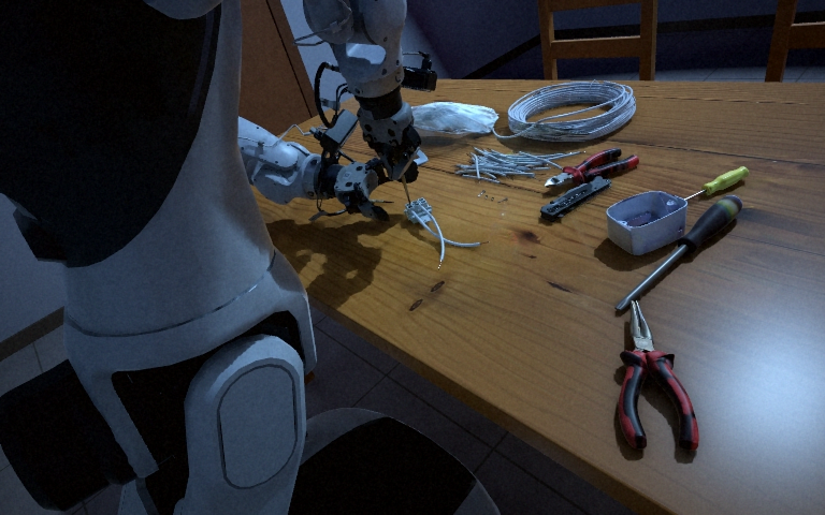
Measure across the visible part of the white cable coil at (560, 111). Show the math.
Actual span ≈ 25.1 cm
Edge pixels: (508, 111), (634, 111)
Apparent span = 634 − 508 = 126 px
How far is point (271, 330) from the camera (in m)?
0.545
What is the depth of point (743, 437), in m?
0.385
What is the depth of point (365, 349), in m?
1.687
